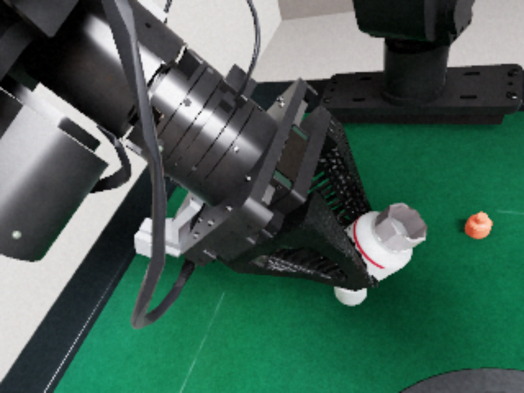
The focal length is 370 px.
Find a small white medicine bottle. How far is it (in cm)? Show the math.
Position in the image: (370, 236)
Endpoints: (361, 253), (422, 218)
Apparent span = sqrt((422 - 361)^2 + (253 - 218)^2) = 70 px
True span: about 3.7 cm
Distance = focal length * true span / apparent span = 370 * 3.7 / 70 = 19.6 cm
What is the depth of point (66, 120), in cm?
15.8
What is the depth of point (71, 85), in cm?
15.7
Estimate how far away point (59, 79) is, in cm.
15.6
